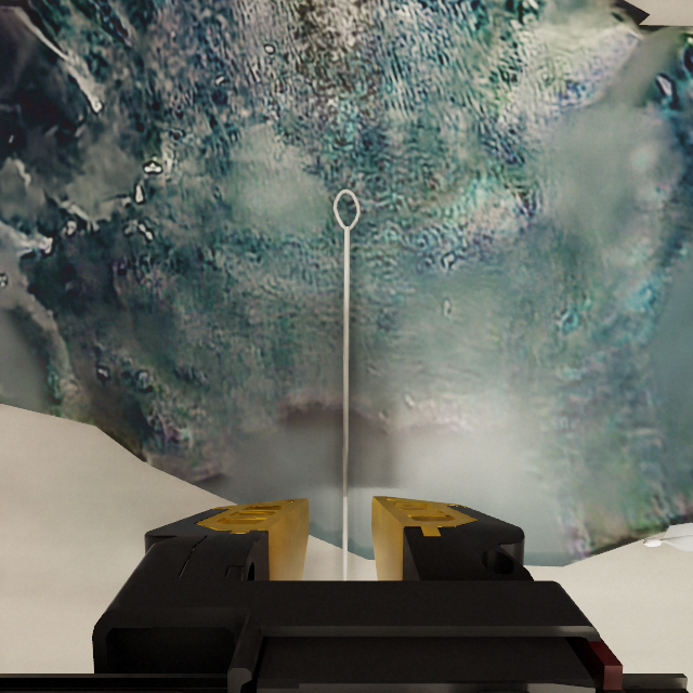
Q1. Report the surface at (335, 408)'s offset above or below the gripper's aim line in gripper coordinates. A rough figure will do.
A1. 0.04 m up

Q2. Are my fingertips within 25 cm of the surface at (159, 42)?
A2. Yes

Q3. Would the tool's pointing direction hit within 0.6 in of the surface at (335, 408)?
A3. No

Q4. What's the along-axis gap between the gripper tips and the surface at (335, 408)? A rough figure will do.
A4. About 0.02 m

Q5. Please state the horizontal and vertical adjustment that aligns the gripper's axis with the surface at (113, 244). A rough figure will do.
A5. 0.09 m left, 0.10 m up

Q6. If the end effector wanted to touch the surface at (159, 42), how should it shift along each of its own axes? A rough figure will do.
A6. 0.07 m left, 0.18 m up, 0.01 m forward

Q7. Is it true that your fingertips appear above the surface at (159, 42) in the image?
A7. No

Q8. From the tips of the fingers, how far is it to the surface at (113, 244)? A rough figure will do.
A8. About 0.14 m

